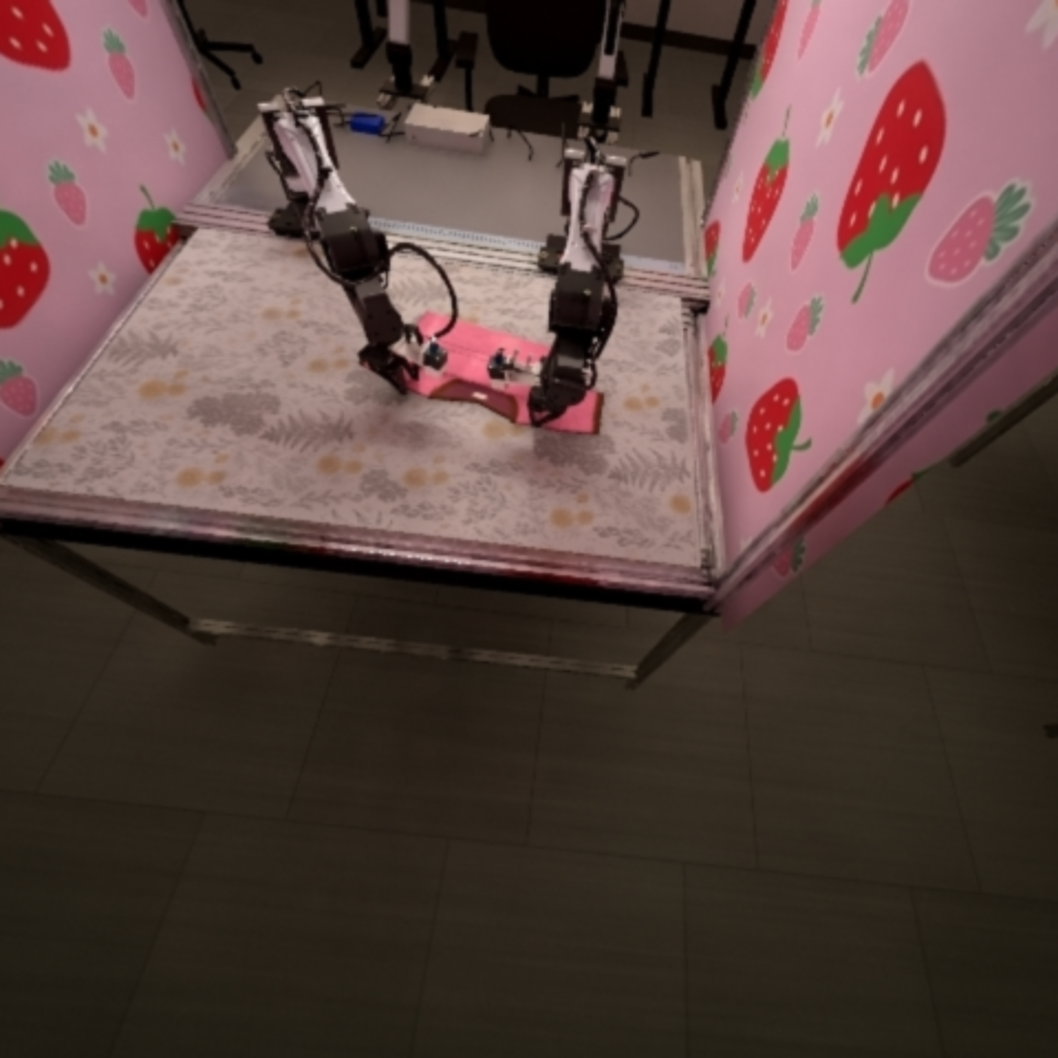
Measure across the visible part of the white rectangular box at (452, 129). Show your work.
True size: about 22.1 cm
Opposite edges: (405, 122), (489, 136)
Size in pixels = sqrt((489 - 405)^2 + (136 - 122)^2) = 85 px
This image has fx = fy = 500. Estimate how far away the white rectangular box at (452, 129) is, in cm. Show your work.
Distance = focal length * true size / size in pixels = 500 * 22.1 / 85 = 130.0 cm
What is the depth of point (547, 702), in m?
1.422
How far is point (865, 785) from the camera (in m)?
1.398
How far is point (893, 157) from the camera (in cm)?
53.0
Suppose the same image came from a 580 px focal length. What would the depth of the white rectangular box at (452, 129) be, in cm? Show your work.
Distance = focal length * true size / size in pixels = 580 * 22.1 / 85 = 150.8 cm
